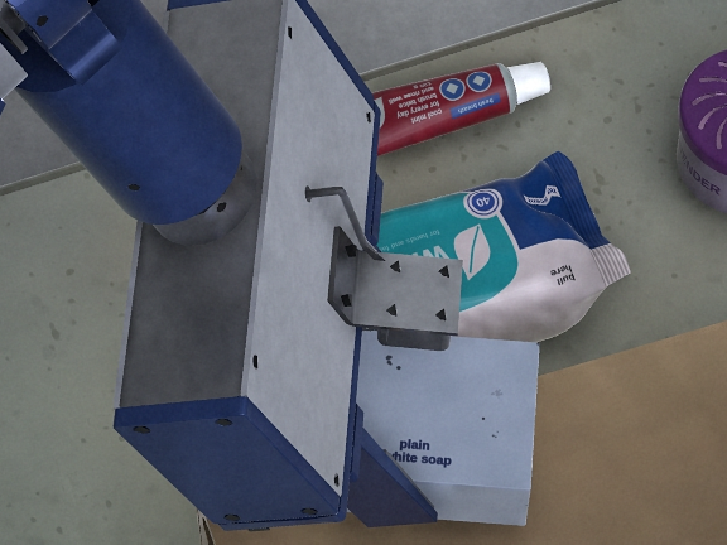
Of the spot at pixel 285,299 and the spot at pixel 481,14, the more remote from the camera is the spot at pixel 481,14.
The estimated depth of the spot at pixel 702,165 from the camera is 119.7 cm.
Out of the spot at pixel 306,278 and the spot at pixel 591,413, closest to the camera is the spot at pixel 306,278.
